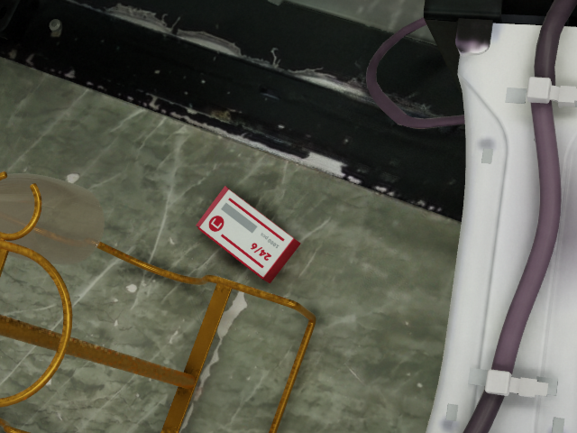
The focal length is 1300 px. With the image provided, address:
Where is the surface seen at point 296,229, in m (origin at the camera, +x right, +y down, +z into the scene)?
(0.006, 0.010, 0.959)

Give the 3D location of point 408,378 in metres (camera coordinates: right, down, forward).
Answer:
(0.084, 0.113, 0.905)

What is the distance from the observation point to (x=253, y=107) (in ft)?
3.26

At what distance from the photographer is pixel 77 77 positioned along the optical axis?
3.433ft

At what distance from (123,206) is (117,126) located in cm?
6.7

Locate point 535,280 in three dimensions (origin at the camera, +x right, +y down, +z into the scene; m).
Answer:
(0.077, 0.020, 0.405)

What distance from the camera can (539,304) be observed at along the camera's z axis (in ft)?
1.35

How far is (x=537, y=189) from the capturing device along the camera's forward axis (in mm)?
421

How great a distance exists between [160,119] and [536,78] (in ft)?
2.06

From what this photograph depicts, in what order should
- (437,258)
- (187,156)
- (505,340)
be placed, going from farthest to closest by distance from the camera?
(187,156), (437,258), (505,340)

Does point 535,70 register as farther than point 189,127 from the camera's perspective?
No

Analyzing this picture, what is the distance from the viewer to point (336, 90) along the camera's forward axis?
0.98 meters

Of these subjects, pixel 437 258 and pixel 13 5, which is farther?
pixel 13 5

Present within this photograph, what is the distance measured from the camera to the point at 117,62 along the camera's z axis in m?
1.04

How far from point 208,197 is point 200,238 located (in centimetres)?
3.3

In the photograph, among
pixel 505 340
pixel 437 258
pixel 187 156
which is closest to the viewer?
pixel 505 340

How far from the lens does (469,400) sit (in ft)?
1.36

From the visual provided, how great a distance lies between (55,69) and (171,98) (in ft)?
0.36

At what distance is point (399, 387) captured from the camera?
90.6 centimetres

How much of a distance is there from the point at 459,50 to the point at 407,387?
0.50 metres

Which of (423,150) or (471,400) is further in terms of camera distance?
(423,150)

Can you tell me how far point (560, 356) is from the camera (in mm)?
409

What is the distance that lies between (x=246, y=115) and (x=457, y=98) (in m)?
0.16
